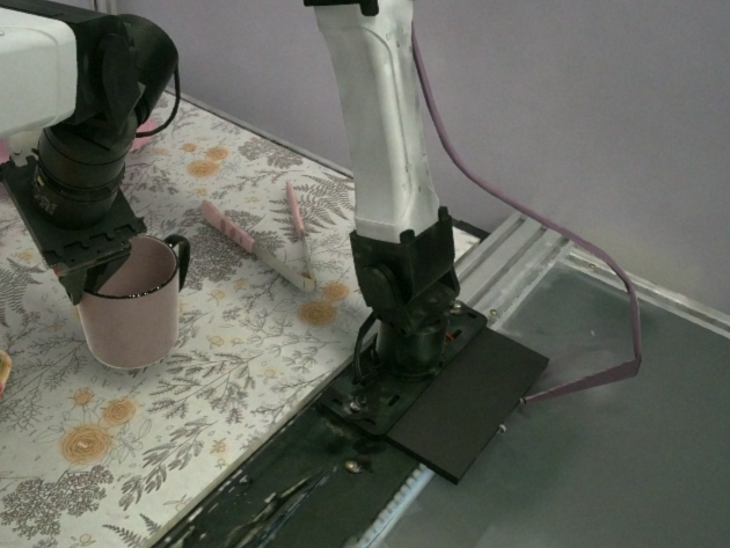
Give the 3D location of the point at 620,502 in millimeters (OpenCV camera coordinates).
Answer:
(215, 192, 676)

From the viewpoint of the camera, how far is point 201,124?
1.11m

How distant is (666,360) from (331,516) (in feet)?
1.28

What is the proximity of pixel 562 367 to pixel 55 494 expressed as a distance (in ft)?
1.56

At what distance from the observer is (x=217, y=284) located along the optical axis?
2.804 feet

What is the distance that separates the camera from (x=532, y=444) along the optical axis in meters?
0.72

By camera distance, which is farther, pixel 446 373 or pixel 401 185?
pixel 446 373

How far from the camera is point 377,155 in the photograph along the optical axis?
2.109 feet

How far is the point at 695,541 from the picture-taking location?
65.2cm

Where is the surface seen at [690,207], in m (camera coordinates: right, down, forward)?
(0.352, -0.071, 0.871)

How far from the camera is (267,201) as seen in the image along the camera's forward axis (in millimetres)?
982

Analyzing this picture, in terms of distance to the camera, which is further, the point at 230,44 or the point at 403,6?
the point at 230,44

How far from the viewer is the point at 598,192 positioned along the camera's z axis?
36.52 inches

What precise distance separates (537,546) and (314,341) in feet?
0.95

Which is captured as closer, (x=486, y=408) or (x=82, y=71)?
(x=82, y=71)

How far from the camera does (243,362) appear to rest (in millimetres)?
770

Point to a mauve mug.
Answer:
(137,307)

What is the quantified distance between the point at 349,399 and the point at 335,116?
1.670 feet
